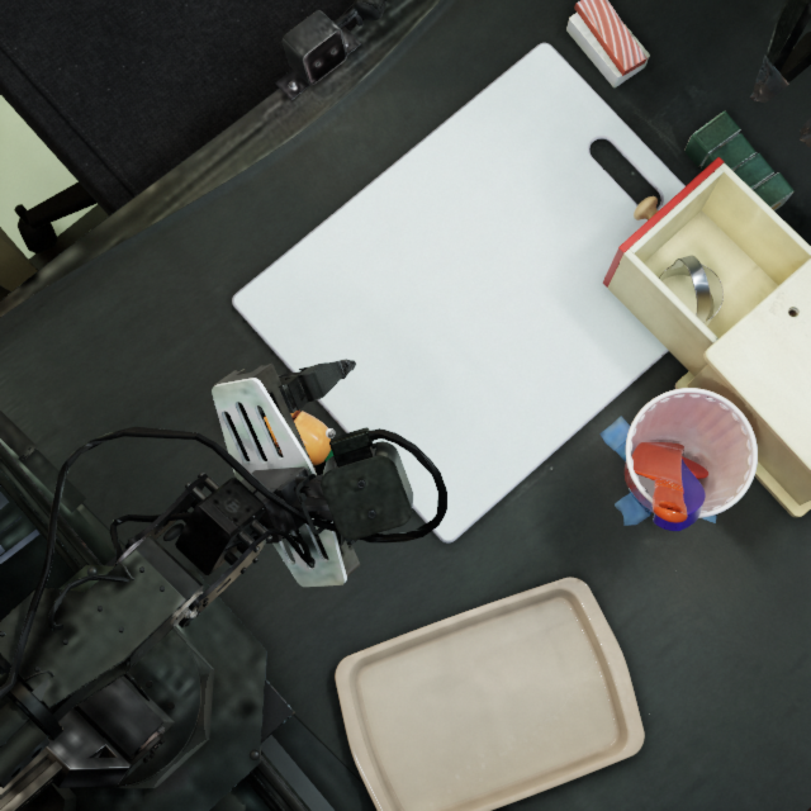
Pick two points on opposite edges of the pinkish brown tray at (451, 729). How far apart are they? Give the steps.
True size ≈ 22.9 cm
Opposite edges: (352, 757), (623, 657)
Apparent size = sqrt((623 - 352)^2 + (757 - 657)^2) = 289 px
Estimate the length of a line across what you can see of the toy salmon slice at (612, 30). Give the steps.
True size ≈ 2.6 cm
Opposite edges: (598, 41), (623, 24)
Apparent size = sqrt((623 - 598)^2 + (41 - 24)^2) = 30 px
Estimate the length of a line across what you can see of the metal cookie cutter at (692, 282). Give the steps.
True size ≈ 5.5 cm
Opposite edges: (674, 263), (719, 309)
Apparent size = sqrt((719 - 674)^2 + (309 - 263)^2) = 64 px
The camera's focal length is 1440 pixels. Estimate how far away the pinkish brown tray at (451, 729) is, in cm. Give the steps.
Depth = focal length * true size / apparent size = 1440 * 22.9 / 289 = 114.1 cm
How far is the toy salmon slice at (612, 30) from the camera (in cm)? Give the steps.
Depth = focal length * true size / apparent size = 1440 * 2.6 / 30 = 124.8 cm
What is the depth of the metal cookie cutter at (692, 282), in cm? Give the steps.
Depth = focal length * true size / apparent size = 1440 * 5.5 / 64 = 123.8 cm
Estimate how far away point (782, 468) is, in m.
1.154
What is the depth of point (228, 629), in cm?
111.2
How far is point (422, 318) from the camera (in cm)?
121.2
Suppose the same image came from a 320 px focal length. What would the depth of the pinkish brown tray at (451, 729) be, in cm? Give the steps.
Depth = focal length * true size / apparent size = 320 * 22.9 / 289 = 25.4 cm
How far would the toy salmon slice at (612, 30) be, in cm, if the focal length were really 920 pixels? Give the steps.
Depth = focal length * true size / apparent size = 920 * 2.6 / 30 = 79.7 cm
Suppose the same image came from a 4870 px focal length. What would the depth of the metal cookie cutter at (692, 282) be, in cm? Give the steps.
Depth = focal length * true size / apparent size = 4870 * 5.5 / 64 = 418.5 cm
